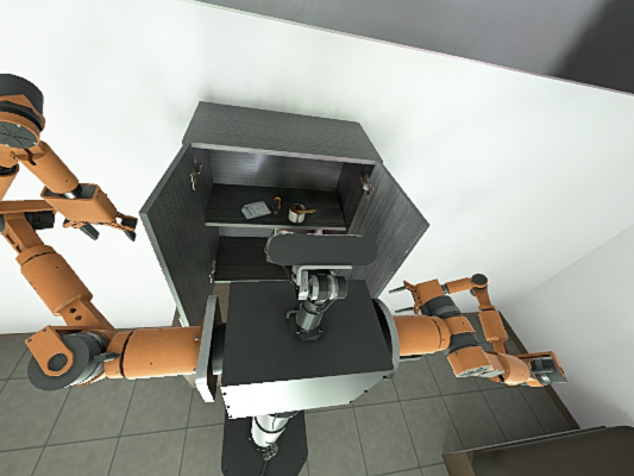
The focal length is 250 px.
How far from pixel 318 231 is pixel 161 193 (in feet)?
2.831

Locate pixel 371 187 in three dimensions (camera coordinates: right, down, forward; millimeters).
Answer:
(181, -170, 838)

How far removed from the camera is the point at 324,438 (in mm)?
1788

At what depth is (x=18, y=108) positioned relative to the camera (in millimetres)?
329

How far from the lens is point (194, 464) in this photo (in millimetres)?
1553

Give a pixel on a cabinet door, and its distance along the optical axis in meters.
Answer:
(177,257), 0.648 meters

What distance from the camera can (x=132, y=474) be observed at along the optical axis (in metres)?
1.466

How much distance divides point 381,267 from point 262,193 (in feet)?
2.047

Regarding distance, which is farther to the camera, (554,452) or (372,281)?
(554,452)

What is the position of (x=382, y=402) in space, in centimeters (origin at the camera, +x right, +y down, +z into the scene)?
(52.1, 131.8, 202.7)

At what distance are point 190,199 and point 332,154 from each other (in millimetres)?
445

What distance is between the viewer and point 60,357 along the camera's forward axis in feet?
1.154

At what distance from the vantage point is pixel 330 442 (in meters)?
1.781

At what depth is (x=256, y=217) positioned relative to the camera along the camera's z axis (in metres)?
1.007

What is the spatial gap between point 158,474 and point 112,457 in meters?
0.307

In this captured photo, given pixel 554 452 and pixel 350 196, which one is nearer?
pixel 350 196

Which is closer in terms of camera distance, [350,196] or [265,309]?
[265,309]

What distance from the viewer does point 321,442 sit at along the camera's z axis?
177.1cm
